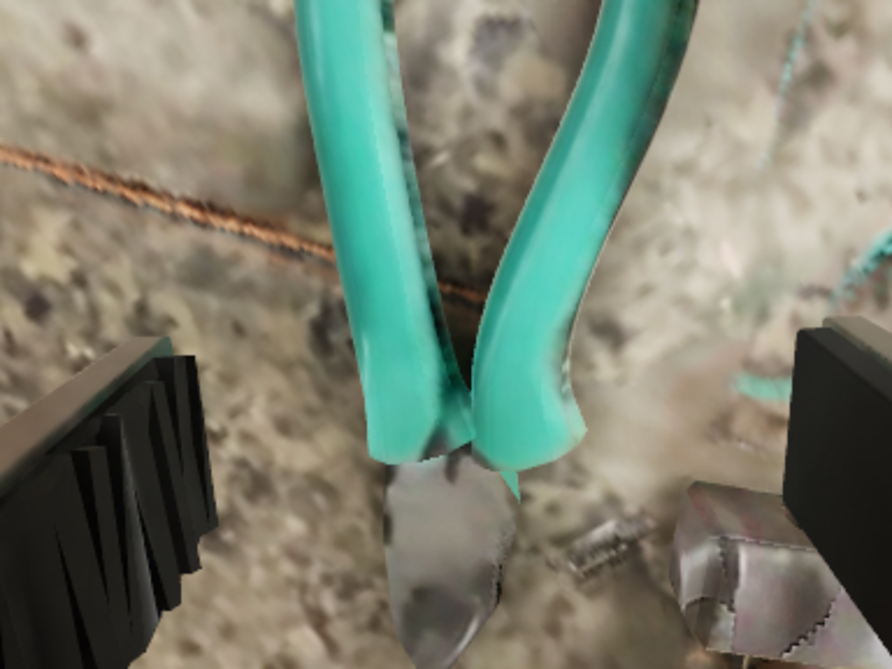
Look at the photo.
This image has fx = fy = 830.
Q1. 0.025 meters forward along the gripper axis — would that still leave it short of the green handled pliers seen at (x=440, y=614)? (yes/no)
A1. yes

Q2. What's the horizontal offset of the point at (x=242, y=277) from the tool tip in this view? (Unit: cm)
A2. I'd say 4.1 centimeters left.

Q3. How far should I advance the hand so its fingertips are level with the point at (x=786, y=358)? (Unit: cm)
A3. Roughly 5.5 centimeters.

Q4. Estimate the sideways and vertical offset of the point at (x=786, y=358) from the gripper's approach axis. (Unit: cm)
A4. The sideways and vertical offset from the gripper's axis to the point at (x=786, y=358) is 5.0 centimeters right and 1.2 centimeters down.

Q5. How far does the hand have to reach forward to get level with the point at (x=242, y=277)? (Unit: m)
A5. 0.055 meters more.

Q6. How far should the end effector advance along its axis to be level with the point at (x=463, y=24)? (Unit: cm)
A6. 5.5 centimeters along the approach axis.

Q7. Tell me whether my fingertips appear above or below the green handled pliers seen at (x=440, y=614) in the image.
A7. In the image, the fingertips are above the green handled pliers seen at (x=440, y=614).

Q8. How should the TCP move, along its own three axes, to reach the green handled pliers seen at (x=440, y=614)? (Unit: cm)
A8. It's 0.9 centimeters left, 5.4 centimeters down and 4.3 centimeters forward.

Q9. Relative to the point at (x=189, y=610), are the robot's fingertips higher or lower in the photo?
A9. In the photo, the robot's fingertips appear higher than the point at (x=189, y=610).

